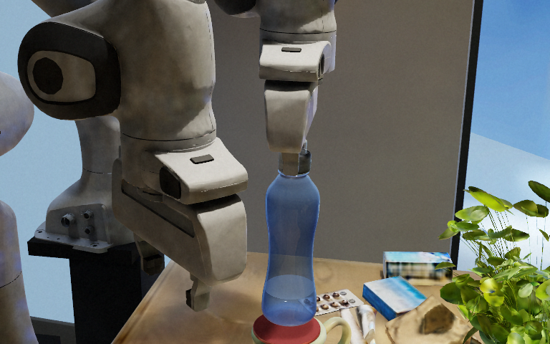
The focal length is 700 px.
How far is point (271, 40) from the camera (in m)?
0.772
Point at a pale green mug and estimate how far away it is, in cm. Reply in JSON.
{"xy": [324, 330], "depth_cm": 92.4}
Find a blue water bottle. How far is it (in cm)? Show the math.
Position in the image: (288, 208)
Edge pixels: (268, 247), (313, 248)
Size in pixels = sqrt((313 - 268)^2 + (248 - 247)^2) = 45 px
Actual size ≈ 5.7 cm
Depth = focal length * actual size / size in pixels = 700 * 5.7 / 45 = 88.7 cm
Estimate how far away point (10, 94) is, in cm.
85.6
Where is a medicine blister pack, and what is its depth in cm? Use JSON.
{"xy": [326, 305], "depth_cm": 113.2}
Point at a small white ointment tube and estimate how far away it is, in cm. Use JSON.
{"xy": [366, 320], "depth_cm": 107.9}
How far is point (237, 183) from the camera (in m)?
0.604
